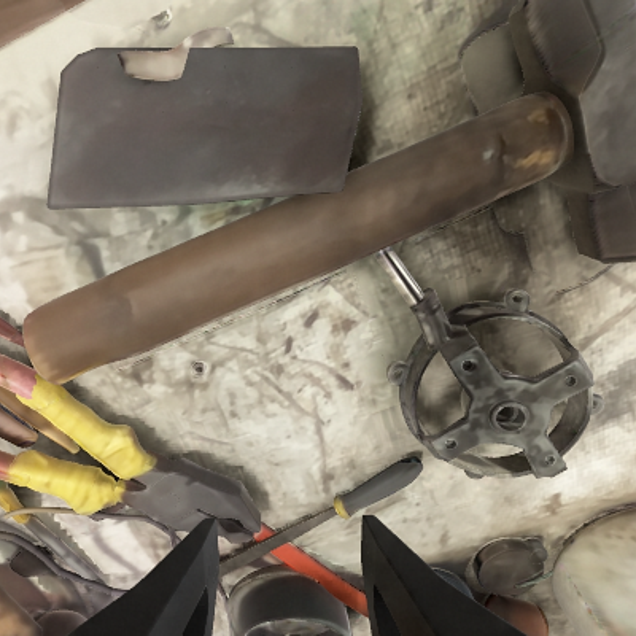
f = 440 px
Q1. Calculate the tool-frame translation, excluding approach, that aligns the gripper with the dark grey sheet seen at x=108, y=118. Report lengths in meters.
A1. To center the dark grey sheet seen at x=108, y=118 on the tool axis, the gripper moves 0.07 m to the left and 0.11 m up.

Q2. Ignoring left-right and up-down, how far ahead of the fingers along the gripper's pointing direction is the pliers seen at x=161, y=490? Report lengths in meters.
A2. It's 0.11 m.

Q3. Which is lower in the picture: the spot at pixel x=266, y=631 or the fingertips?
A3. In the picture, the spot at pixel x=266, y=631 appears lower than the fingertips.

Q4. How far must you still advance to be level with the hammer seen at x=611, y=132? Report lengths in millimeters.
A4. That'd be 75 mm.

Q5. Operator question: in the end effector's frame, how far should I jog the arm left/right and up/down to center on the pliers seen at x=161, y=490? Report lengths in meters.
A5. Move the gripper 0.07 m to the left and 0.07 m down.

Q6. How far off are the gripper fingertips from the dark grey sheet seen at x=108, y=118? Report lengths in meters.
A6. It measures 0.17 m.

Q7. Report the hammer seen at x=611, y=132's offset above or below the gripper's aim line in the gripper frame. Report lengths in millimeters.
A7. It's 103 mm up.

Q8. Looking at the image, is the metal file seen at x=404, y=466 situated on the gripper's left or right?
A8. Right, no doubt.

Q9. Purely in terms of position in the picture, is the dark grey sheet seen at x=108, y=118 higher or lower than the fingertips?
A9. The dark grey sheet seen at x=108, y=118 is higher in the picture.

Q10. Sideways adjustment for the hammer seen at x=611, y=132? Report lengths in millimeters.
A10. Roughly 113 mm to the right.

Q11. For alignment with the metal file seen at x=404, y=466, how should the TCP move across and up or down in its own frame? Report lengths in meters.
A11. The alignment correction needed for the metal file seen at x=404, y=466 in the end effector's frame is 0.07 m to the right and 0.06 m down.

